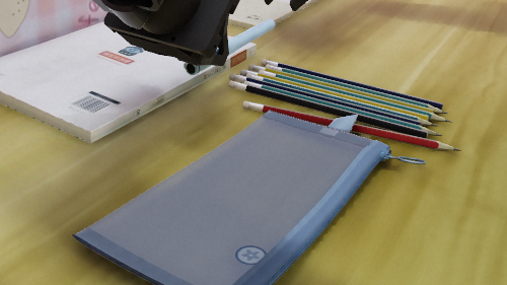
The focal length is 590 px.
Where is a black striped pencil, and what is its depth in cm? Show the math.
Pixel: (334, 111)
Endpoints: (229, 83), (426, 135)
Span in the image = sqrt((426 - 229)^2 + (135 - 83)^2) = 204 px
Actual span ≈ 18.8 cm
Depth = focal length * actual span / span in the image = 590 * 18.8 / 204 = 54.4 cm
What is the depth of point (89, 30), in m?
0.651
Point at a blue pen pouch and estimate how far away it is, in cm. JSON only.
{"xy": [269, 191], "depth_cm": 40.3}
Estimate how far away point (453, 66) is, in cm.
64.5
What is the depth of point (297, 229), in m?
0.364
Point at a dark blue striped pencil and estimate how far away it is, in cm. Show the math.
Pixel: (434, 104)
Endpoints: (261, 61), (443, 106)
Span in the image = sqrt((443 - 261)^2 + (106 - 61)^2) = 187 px
Actual span ≈ 18.8 cm
Depth = focal length * actual span / span in the image = 590 * 18.8 / 187 = 59.3 cm
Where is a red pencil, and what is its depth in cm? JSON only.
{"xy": [435, 145], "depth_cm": 48.0}
